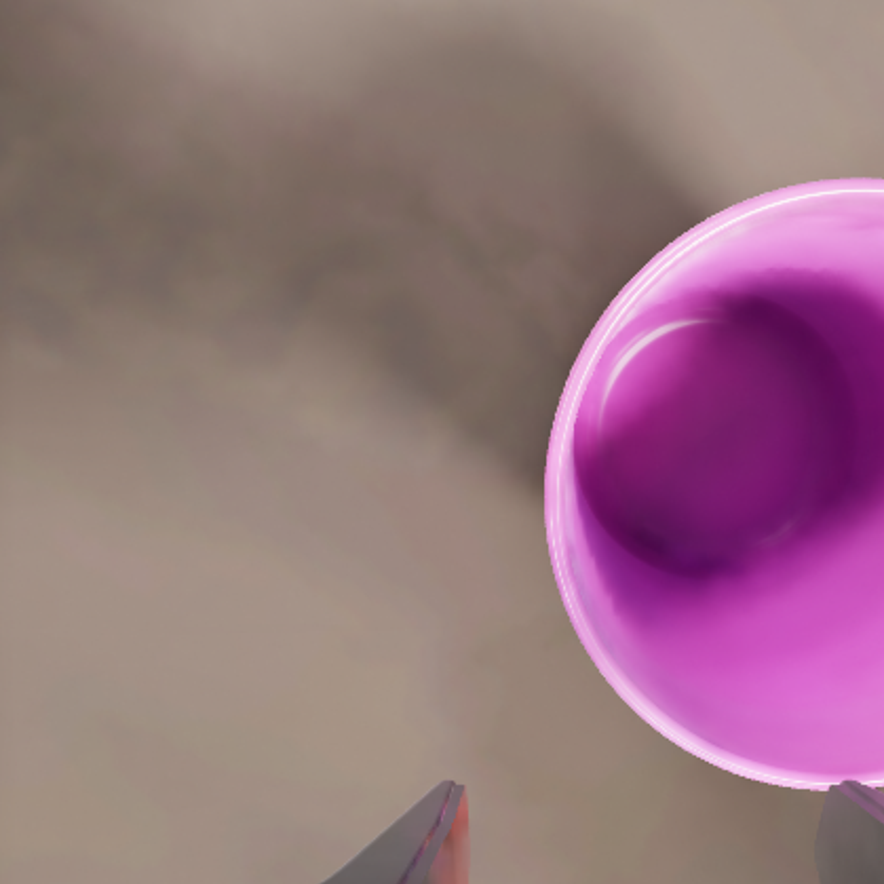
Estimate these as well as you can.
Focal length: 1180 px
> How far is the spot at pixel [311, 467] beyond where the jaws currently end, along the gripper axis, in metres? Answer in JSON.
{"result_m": 0.102}
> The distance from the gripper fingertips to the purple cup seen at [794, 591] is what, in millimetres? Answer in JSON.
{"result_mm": 97}
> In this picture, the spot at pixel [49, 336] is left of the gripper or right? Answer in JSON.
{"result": "left"}
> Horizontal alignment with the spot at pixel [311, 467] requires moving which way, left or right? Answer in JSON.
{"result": "left"}
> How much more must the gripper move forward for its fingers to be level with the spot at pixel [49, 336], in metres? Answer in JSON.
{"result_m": 0.111}
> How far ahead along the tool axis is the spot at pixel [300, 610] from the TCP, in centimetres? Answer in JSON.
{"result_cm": 8.8}
